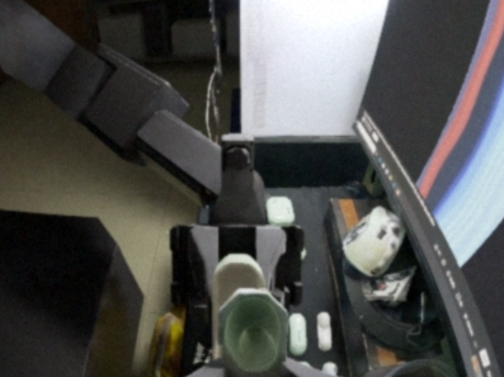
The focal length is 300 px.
The pale green case at (x=282, y=212) — how far ahead of the fingertips along the approach axis?
409 millimeters

What's the planar correction from the current tool axis to the pale green case at (x=282, y=212)?
right by 71 millimeters, up by 32 millimeters

